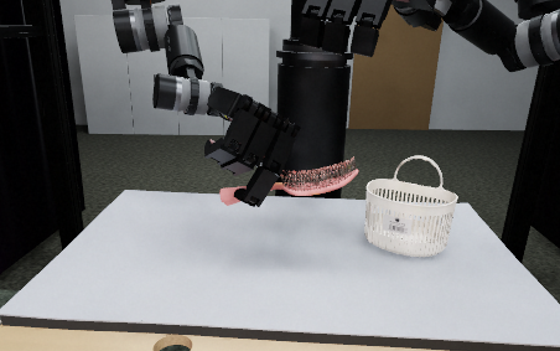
Q1. Measured from the camera, is the white slotted basket at x=384, y=226 farther than the pink hairbrush at x=296, y=190? (Y/N)
A1. Y

Q2. Measured from the camera, is pixel x=296, y=37 farther than pixel x=62, y=267? (Y/N)
A2. Y

Q3. Measured from the camera, is pixel x=513, y=227 farther than pixel x=143, y=29? (Y/N)
A3. Y

